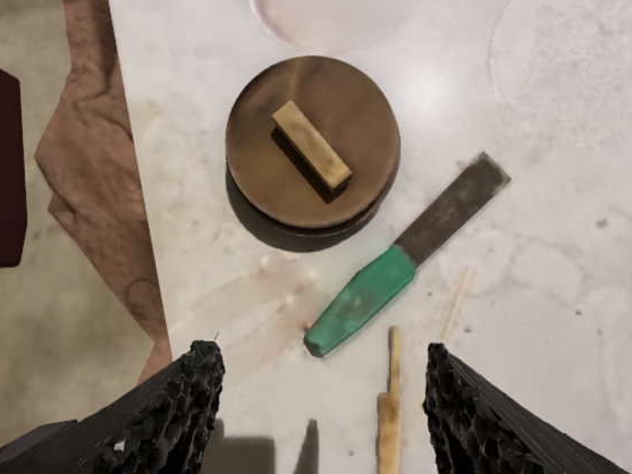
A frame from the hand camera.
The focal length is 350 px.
| distance between the brown round disc at column 309, row 184 and the green handled scraper at column 355, row 304 | 85 millimetres |
| direct distance the spot at pixel column 398, row 367–the spot at pixel column 292, row 90 | 195 millimetres |
| the green handled scraper at column 355, row 304 distance from lens | 231 millimetres |
| range offset the spot at pixel column 100, row 248 behind the spot at pixel column 413, row 243 | 185 millimetres |
| camera depth of the brown round disc at column 309, row 184 | 218 millimetres |
